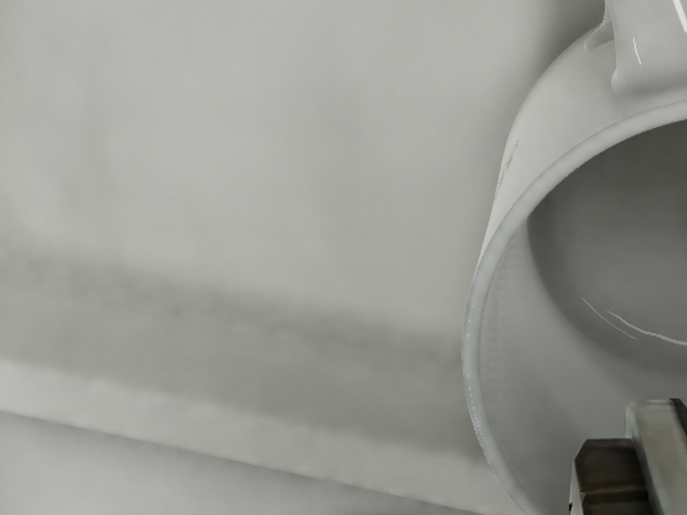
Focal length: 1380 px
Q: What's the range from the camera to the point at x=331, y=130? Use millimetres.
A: Maybe 295 millimetres.
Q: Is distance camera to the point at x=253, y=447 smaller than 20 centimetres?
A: Nope
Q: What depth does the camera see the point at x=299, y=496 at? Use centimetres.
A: Estimated at 33 centimetres.
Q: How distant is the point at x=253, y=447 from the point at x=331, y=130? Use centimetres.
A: About 7 centimetres.
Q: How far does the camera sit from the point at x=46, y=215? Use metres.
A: Roughly 0.31 metres.
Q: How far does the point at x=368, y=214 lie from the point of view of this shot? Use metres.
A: It's 0.30 metres away.
